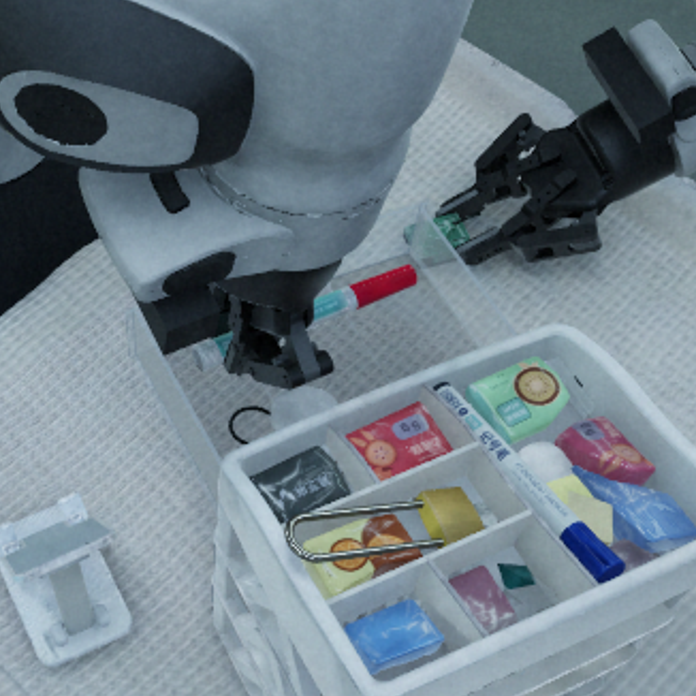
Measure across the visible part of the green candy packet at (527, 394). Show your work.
Physical size ≈ 4.0 cm
Endpoints: (514, 365), (543, 430)
Size in pixels = √((543 - 514)² + (430 - 365)²) = 71 px
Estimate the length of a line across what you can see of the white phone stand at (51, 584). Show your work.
Physical size ≈ 6.6 cm
Endpoints: (14, 601), (104, 562)
Size in pixels = √((104 - 14)² + (601 - 562)²) = 98 px
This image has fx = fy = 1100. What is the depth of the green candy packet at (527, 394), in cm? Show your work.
Depth = focal length · physical size / size in pixels = 1100 · 4.0 / 71 = 62.0 cm
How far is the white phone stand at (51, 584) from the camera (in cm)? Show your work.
Depth = focal length · physical size / size in pixels = 1100 · 6.6 / 98 = 74.1 cm
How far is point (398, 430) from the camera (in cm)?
58.1
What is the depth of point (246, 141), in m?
0.40
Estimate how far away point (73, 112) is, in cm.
36.8
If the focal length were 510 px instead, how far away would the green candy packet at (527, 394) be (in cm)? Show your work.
Depth = focal length · physical size / size in pixels = 510 · 4.0 / 71 = 28.7 cm
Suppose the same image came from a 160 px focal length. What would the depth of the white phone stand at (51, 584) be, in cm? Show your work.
Depth = focal length · physical size / size in pixels = 160 · 6.6 / 98 = 10.8 cm
